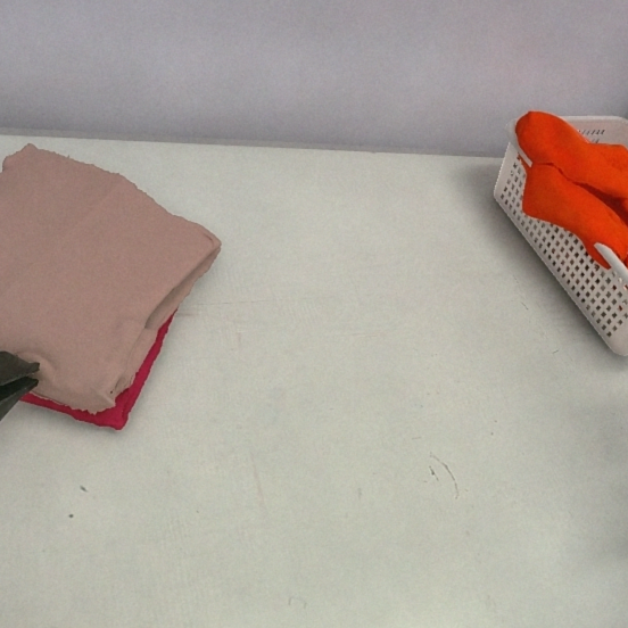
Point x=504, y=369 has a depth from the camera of 25.3 inches.
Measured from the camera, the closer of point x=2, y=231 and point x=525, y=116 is point x=2, y=231.
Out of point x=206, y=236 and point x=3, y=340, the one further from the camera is point x=206, y=236.
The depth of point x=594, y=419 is 24.8 inches.
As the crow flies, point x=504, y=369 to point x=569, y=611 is 9.7 inches.
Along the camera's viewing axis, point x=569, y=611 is 19.3 inches out.
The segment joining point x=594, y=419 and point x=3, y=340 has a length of 23.0 inches.
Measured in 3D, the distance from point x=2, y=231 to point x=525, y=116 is 24.0 inches.
